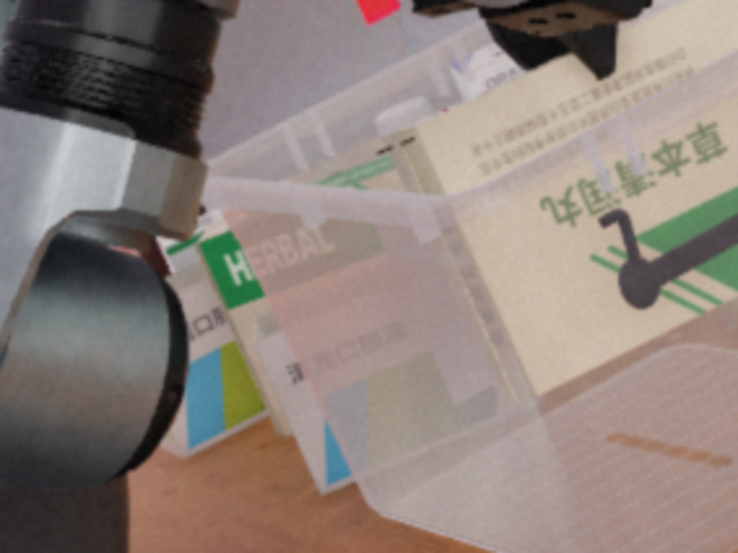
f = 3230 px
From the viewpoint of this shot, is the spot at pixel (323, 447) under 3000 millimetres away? yep
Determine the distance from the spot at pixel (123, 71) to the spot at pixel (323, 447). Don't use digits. five hundred thirty-two millimetres
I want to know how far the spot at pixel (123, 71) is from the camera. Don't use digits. eight hundred thirty-two millimetres
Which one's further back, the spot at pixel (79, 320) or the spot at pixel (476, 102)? the spot at pixel (476, 102)
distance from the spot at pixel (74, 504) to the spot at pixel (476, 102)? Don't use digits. one hundred ninety millimetres
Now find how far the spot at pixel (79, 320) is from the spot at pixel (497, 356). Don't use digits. two hundred sixty-eight millimetres
